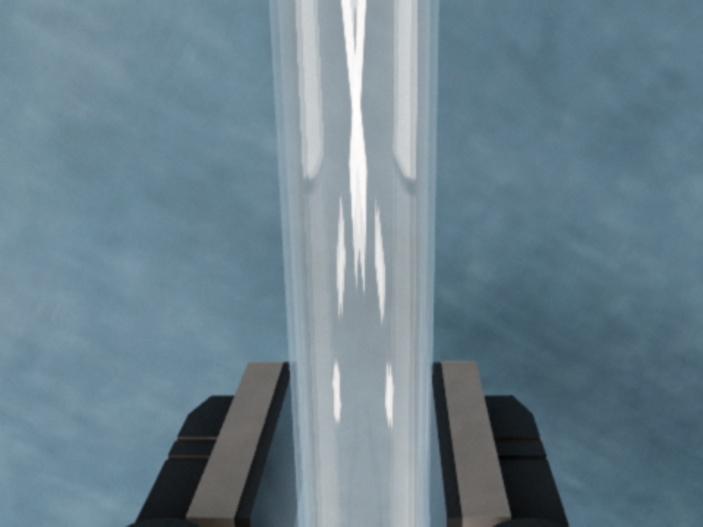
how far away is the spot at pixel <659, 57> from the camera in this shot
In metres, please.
~0.167 m
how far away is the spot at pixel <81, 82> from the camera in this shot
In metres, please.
~0.174 m
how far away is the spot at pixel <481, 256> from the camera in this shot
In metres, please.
~0.185 m
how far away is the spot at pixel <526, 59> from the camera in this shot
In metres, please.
~0.168 m
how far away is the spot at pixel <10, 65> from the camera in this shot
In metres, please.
~0.174 m
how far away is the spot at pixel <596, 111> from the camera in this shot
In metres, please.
~0.172 m
